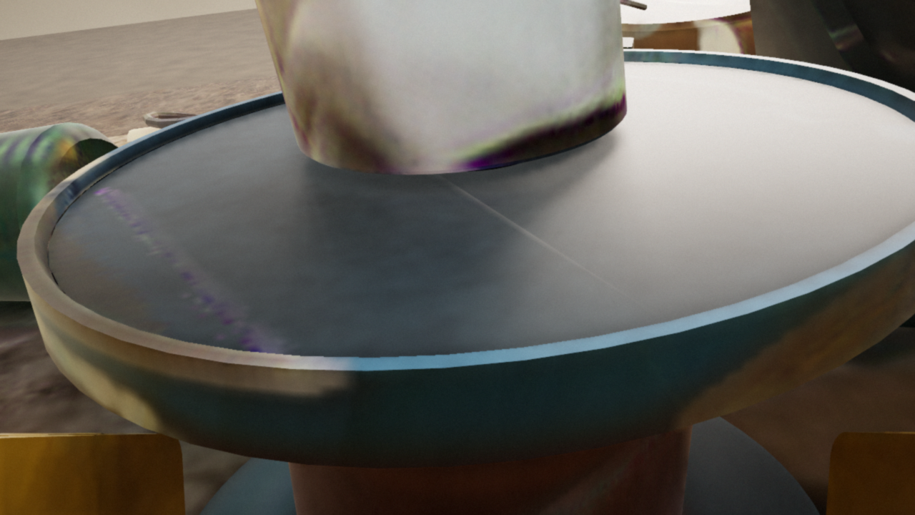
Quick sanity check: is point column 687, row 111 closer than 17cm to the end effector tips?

yes

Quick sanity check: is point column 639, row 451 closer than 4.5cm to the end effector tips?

yes

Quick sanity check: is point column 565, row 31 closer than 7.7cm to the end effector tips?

yes

